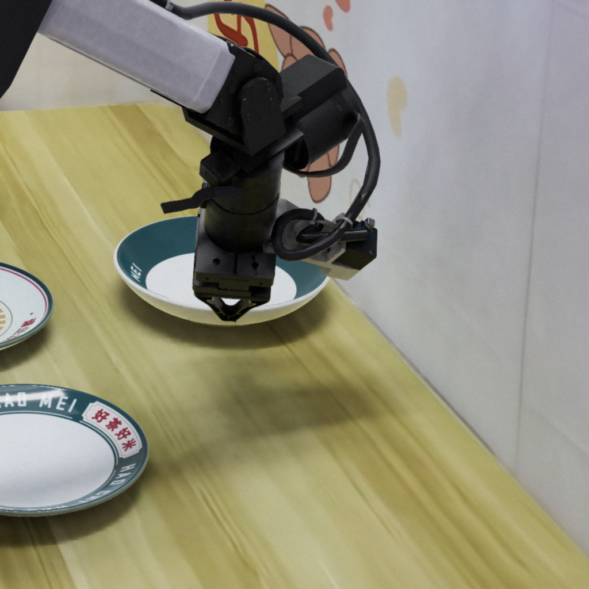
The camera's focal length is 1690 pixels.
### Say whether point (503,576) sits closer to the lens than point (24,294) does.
yes

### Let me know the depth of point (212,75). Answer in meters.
1.19 m

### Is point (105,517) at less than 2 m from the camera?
yes

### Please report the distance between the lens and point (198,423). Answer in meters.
1.41 m

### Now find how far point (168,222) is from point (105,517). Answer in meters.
0.46 m

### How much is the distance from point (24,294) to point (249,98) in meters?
0.42 m

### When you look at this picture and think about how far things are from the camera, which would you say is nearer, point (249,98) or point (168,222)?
point (249,98)

